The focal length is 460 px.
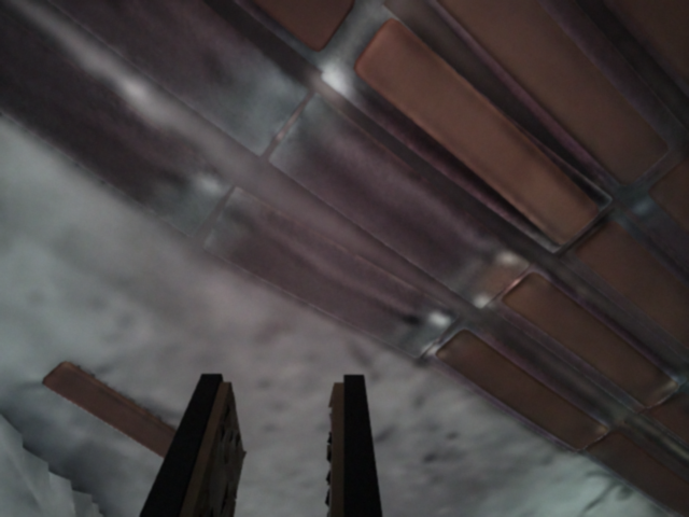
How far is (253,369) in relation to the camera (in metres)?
0.133

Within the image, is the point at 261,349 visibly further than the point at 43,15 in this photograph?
Yes

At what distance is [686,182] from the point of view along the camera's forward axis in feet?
0.340

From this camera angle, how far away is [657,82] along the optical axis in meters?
0.094

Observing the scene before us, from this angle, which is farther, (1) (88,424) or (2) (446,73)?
(1) (88,424)

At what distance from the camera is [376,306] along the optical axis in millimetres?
121

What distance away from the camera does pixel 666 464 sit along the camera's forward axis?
15.5cm

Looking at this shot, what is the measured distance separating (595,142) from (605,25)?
2.3cm

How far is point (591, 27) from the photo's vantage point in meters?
0.089

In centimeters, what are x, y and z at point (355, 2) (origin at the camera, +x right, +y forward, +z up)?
(0.2, 8.6, 4.8)

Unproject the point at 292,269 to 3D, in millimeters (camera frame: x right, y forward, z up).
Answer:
(-13, 115, -3)

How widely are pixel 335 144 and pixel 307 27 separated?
0.92 inches

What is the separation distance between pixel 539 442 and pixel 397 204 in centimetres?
9.8

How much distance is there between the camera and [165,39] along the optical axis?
89mm

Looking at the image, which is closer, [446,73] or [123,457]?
[446,73]

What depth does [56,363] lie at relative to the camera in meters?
0.131

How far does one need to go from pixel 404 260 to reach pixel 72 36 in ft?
0.276
